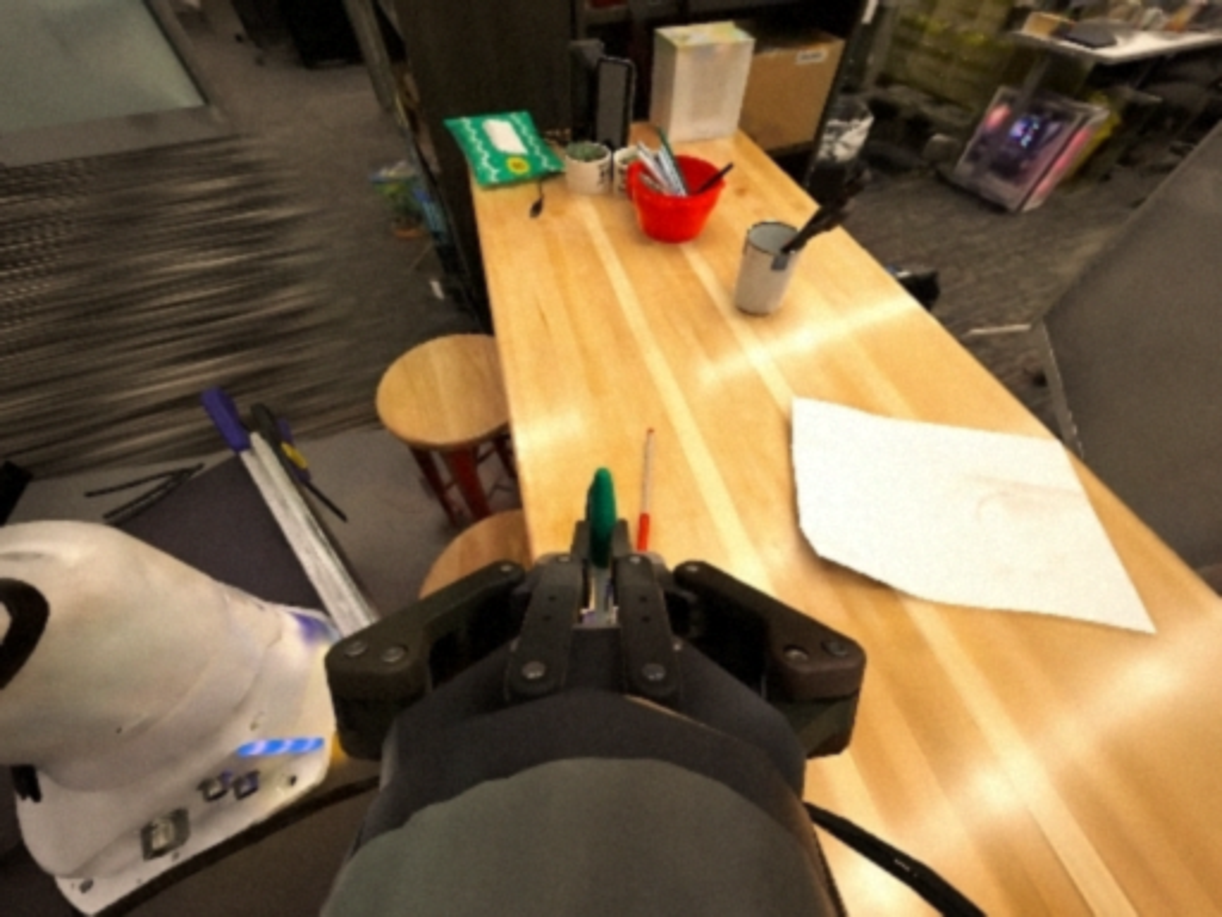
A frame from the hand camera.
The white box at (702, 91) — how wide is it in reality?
184 millimeters
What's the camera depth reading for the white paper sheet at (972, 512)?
442 millimeters
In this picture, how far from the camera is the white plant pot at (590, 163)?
754 millimeters
